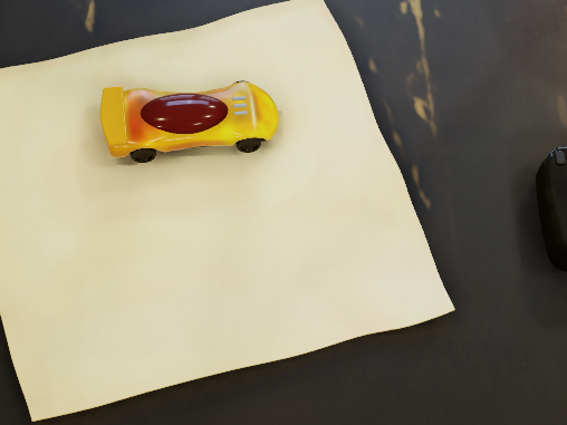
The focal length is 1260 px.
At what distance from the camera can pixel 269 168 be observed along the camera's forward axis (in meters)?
0.52

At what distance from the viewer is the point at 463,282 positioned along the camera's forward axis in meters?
0.49

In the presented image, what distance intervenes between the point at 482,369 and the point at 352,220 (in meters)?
0.08

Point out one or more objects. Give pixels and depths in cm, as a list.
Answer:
- white napkin (146, 301): 48.5 cm
- toy car (240, 115): 51.4 cm

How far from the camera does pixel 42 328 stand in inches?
18.82

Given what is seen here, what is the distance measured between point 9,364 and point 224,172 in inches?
4.53

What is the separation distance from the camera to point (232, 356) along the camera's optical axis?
1.547ft

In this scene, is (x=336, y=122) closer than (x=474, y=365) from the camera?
No

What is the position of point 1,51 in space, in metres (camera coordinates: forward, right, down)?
(0.549, -0.122, -0.069)

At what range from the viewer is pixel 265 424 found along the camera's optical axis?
464 mm

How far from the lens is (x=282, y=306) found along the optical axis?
484 millimetres

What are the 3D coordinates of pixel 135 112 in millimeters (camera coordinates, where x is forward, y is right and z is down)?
(511, -60, -41)

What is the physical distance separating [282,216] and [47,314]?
100mm

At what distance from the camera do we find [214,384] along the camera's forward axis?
0.47 m

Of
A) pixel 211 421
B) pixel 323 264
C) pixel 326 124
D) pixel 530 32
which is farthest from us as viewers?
pixel 530 32

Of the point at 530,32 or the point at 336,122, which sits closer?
the point at 336,122

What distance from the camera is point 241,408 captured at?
467 mm

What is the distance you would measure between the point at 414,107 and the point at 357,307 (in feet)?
0.33
